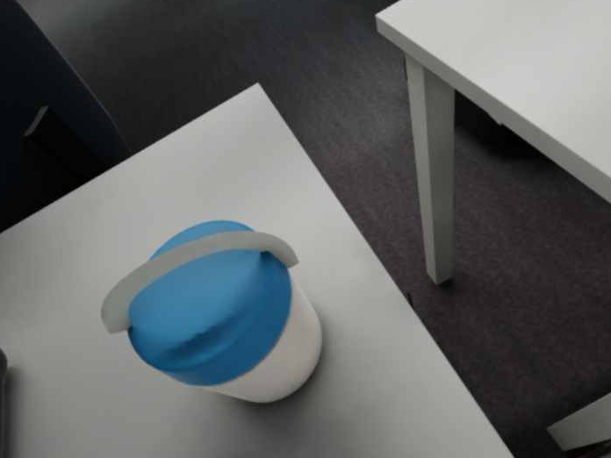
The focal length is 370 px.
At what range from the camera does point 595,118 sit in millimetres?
340

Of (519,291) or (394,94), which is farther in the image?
(394,94)

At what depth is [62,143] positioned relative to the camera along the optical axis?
2.095ft

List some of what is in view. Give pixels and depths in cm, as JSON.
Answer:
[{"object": "white tub", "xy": [223, 301], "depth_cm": 20.9}]

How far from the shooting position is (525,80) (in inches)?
15.40

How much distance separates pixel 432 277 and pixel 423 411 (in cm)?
87.4

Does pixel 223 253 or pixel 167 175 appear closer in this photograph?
pixel 223 253

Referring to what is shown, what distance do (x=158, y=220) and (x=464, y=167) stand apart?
1110 mm

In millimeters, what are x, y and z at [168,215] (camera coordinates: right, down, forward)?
(-165, -14, 446)

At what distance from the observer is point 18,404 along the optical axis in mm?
358

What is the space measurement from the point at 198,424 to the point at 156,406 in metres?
0.05

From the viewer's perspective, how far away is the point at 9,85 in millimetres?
579

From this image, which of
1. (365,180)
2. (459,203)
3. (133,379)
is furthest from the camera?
(365,180)

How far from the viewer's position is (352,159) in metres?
1.46

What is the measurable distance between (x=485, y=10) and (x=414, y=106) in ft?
0.54

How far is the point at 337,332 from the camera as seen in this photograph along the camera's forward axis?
0.30 metres

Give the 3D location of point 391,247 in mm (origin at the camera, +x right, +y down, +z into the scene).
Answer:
(276, 66, 1187)

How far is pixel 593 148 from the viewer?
323 mm
